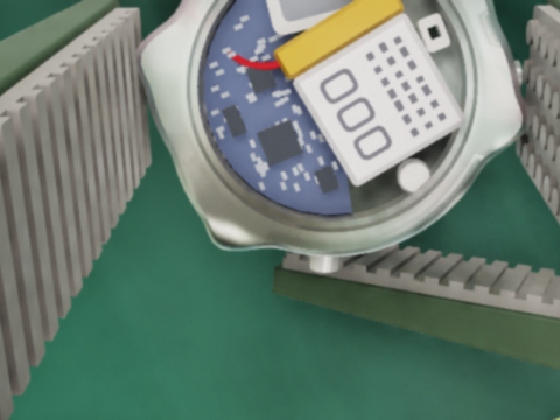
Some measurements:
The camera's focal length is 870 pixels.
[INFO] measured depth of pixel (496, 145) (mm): 113
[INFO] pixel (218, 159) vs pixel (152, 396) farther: pixel (152, 396)
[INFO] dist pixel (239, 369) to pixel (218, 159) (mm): 80
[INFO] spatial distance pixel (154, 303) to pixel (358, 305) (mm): 53
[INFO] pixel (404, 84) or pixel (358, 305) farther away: pixel (358, 305)
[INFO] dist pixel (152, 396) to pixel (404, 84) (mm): 104
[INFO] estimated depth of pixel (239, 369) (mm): 185
